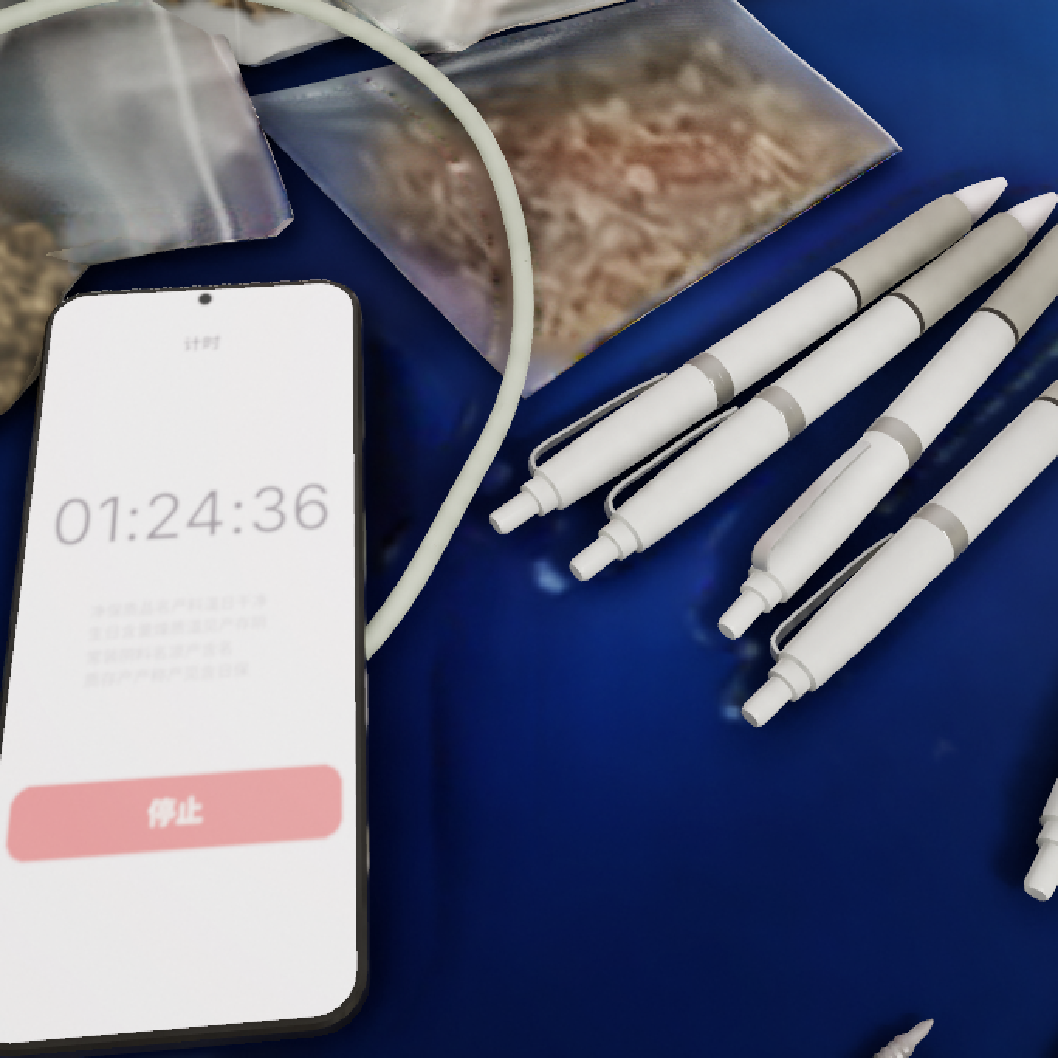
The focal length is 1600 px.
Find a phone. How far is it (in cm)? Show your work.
Position in the image: (239, 905)
Edge pixels: (3, 669), (367, 669)
Span in pixels = 367 - 3 = 364 px
Physical span ≈ 6.8 cm
Depth = focal length × physical span / span in pixels = 1600 × 6.8 / 364 = 29.9 cm
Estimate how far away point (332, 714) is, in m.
0.29
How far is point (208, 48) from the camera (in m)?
0.38
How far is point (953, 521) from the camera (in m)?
0.32
